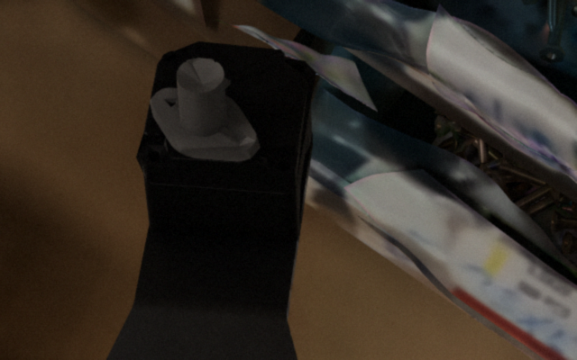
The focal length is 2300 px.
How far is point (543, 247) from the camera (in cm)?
58.0
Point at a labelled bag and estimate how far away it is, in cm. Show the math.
Position in the image: (511, 257)
Edge pixels: (412, 261), (490, 177)
Apparent size = √((490 − 412)² + (261 − 177)²) = 115 px
Real size ≈ 3.0 cm
Depth = focal length × real size ÷ apparent size = 2300 × 3.0 ÷ 115 = 60.0 cm
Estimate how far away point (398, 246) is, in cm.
59.1
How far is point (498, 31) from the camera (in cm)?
53.4
